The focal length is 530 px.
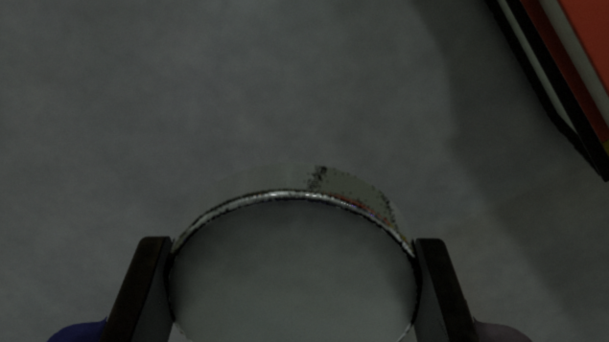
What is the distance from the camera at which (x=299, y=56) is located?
0.224 metres

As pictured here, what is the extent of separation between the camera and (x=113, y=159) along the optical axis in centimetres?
25.0

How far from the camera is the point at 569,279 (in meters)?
0.294

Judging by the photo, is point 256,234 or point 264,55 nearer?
point 256,234

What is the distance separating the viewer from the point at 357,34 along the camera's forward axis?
0.719ft

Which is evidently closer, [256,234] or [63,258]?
[256,234]

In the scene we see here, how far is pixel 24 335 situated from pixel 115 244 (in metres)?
0.097

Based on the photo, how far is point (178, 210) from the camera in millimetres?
266

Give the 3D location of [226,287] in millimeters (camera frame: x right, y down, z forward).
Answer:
(-18, 28, 125)

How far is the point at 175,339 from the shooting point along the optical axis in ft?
1.040

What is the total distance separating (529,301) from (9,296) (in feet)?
0.971

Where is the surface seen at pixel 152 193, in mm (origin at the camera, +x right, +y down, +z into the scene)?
(-75, 11, 260)

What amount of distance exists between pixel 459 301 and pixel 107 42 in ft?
0.583

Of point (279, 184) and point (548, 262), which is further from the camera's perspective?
point (548, 262)

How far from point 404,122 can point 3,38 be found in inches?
6.89

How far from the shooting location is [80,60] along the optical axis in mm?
224

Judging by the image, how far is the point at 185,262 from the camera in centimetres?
12.1
